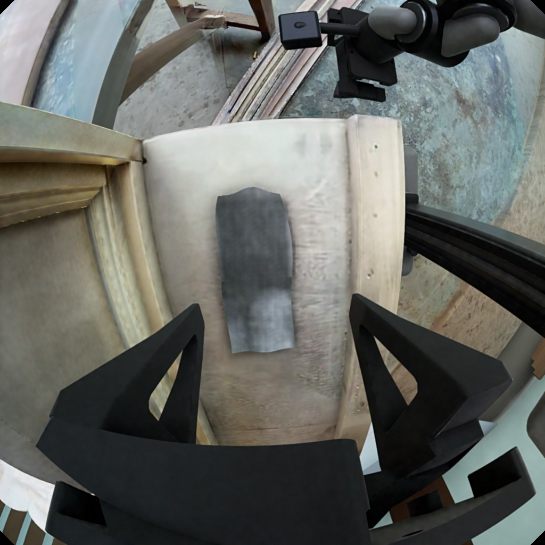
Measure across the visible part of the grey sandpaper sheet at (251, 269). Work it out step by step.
Physical size ≈ 4.6 cm
Edges: (220, 273), (292, 266)
Size in the image = √((292 - 220)² + (273 - 266)²) = 72 px
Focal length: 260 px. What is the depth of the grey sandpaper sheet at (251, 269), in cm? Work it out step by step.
Depth = focal length × physical size / size in the image = 260 × 4.6 / 72 = 16.6 cm
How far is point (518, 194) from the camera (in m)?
0.864
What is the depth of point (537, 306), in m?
0.218
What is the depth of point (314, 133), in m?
0.142
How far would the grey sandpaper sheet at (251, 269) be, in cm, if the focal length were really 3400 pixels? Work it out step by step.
Depth = focal length × physical size / size in the image = 3400 × 4.6 / 72 = 217.2 cm
